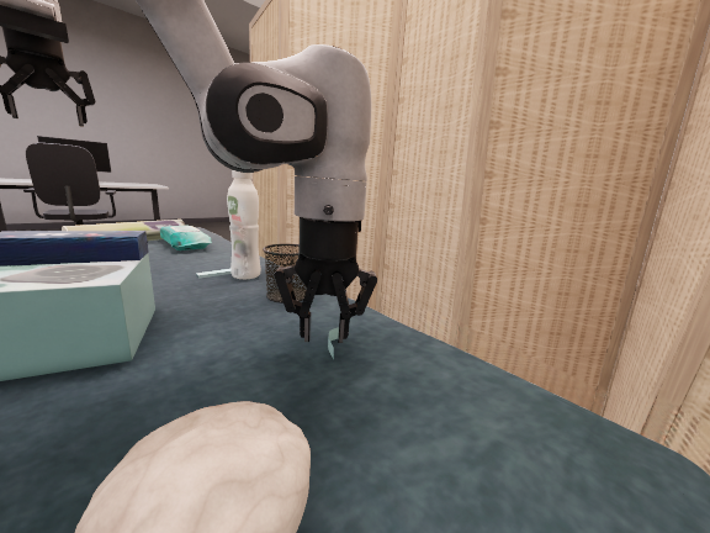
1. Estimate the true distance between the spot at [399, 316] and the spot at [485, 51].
95.4 centimeters.
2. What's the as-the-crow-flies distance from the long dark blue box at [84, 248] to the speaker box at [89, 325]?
12.8 centimeters.
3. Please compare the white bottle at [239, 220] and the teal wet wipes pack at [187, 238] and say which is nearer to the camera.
The white bottle.
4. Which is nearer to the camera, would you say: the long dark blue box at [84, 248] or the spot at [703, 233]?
The long dark blue box at [84, 248].
